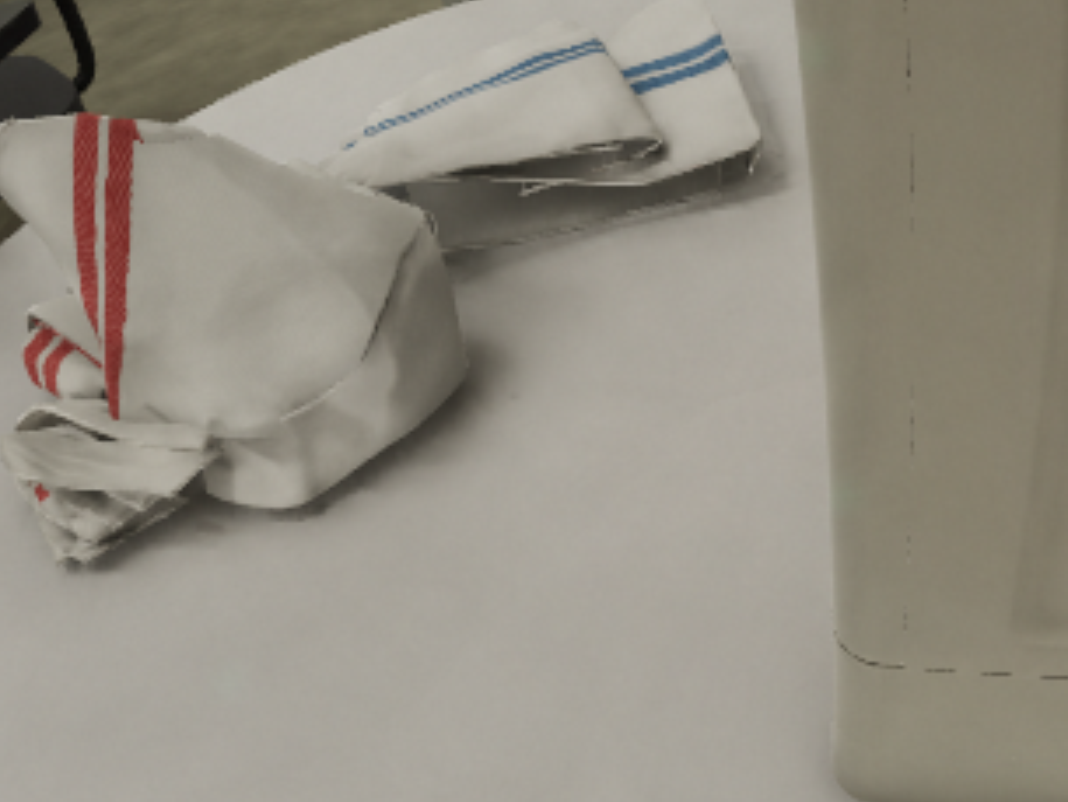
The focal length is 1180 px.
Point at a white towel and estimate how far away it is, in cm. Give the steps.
Pixel: (334, 285)
Opposite edges: (174, 126), (255, 507)
Size in pixels = sqrt((255 - 174)^2 + (507 - 126)^2) = 390 px
Physical size: about 14.2 cm
Depth = focal length * physical size / size in pixels = 1180 * 14.2 / 390 = 43.0 cm
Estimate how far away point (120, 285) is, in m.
0.413
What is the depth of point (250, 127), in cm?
69.4
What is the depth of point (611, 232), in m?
0.530
